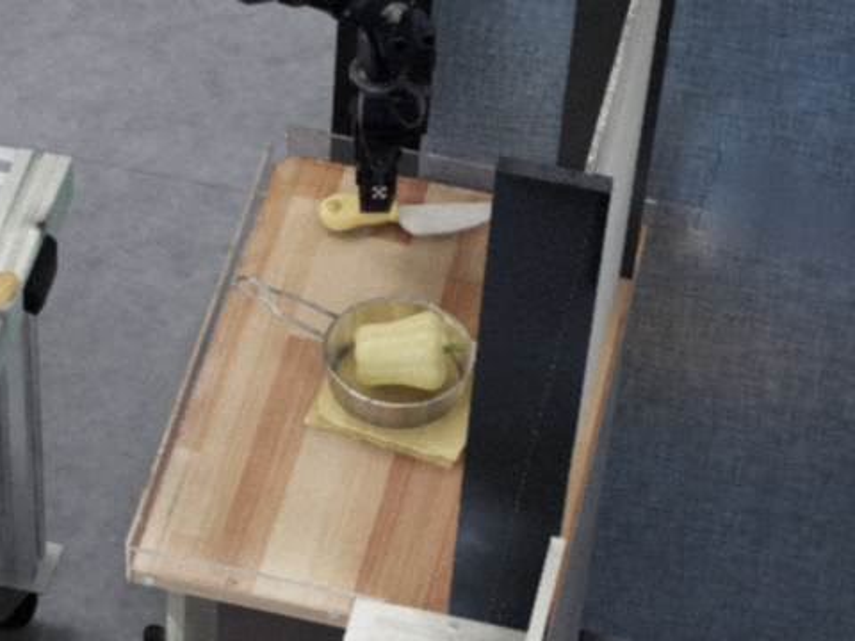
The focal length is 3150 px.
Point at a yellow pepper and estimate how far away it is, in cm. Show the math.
Location: (376, 358)
Edge pixels: (354, 350), (464, 350)
Size in the image = 464 - 354 = 110 px
Actual size ≈ 7.4 cm
Depth = focal length × actual size / size in the image = 3150 × 7.4 / 110 = 211.9 cm
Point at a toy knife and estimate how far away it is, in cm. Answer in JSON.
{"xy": [341, 216], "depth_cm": 220.2}
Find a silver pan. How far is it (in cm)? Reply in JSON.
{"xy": [369, 408], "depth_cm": 206.5}
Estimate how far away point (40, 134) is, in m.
3.052
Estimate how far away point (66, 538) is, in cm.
270.1
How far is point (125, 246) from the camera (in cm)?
294.9
